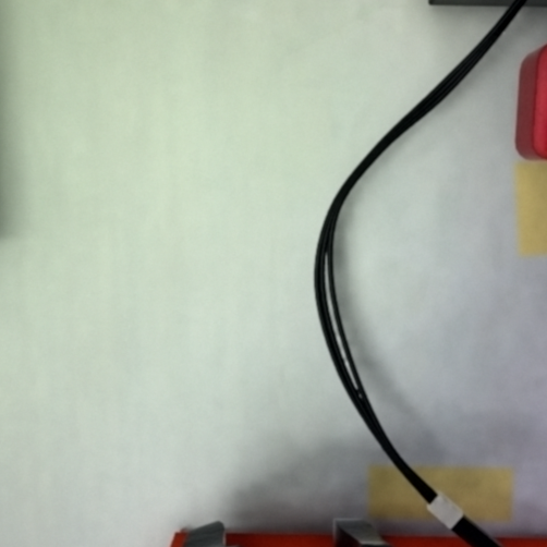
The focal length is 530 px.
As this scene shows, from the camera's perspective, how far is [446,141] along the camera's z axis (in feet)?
0.455

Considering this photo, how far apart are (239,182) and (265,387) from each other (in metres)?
0.059

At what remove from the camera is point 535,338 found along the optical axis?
148 millimetres

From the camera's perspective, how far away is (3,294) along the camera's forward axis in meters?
0.153

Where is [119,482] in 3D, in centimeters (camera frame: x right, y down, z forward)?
(-4.6, 6.2, 16.2)

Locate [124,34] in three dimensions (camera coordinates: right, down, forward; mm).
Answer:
(-39, -62, 137)

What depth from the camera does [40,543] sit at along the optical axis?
16.8cm

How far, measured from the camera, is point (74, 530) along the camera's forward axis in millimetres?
166

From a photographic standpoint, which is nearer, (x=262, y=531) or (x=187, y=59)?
(x=187, y=59)

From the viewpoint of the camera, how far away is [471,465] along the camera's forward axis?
6.14 inches

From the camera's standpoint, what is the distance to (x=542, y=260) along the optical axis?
0.471 feet

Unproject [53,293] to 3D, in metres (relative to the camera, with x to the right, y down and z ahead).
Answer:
(-0.062, 0.006, 0.152)

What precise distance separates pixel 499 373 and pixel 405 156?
67 mm

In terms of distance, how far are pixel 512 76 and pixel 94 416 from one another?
0.149m

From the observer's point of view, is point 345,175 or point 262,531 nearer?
point 345,175

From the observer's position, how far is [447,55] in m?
0.134

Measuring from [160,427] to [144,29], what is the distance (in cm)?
11.0

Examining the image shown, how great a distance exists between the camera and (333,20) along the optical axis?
0.134 m

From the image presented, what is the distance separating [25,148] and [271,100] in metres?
0.067

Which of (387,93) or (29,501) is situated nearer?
(387,93)

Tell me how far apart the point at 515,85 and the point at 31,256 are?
0.455 ft
